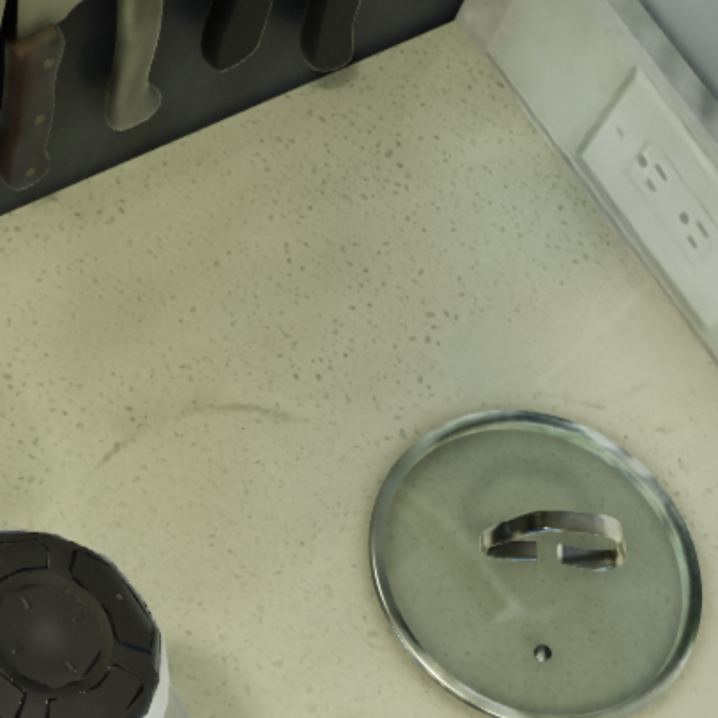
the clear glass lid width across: 7.1 in.
